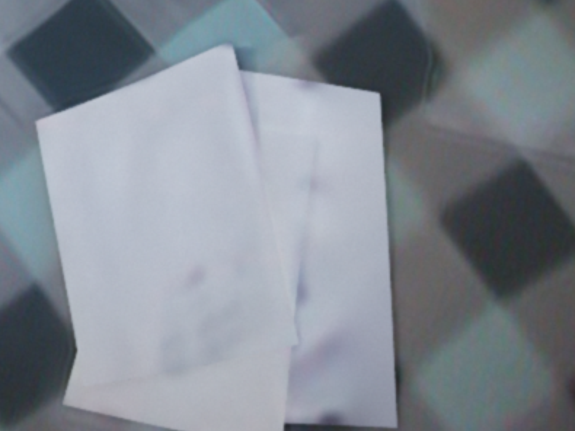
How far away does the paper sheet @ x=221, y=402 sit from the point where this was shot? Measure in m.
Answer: 1.80 m
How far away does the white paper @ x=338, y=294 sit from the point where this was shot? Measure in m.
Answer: 1.80 m
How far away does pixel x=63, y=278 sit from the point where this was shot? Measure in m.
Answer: 1.84 m
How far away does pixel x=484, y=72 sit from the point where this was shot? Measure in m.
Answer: 1.85 m
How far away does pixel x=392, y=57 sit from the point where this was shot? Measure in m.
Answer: 1.85 m
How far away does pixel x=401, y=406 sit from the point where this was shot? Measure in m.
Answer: 1.78 m
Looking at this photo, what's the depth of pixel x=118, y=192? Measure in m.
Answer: 1.84 m
